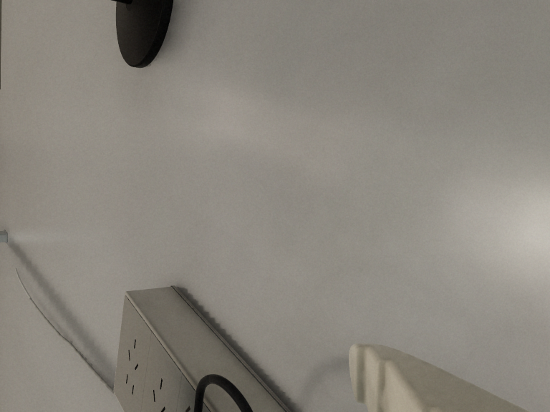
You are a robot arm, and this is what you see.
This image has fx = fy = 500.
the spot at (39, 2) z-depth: 0.75 meters
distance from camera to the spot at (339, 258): 0.23 meters
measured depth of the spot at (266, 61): 0.27 meters
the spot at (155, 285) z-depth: 0.40 meters
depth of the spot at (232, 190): 0.30 meters
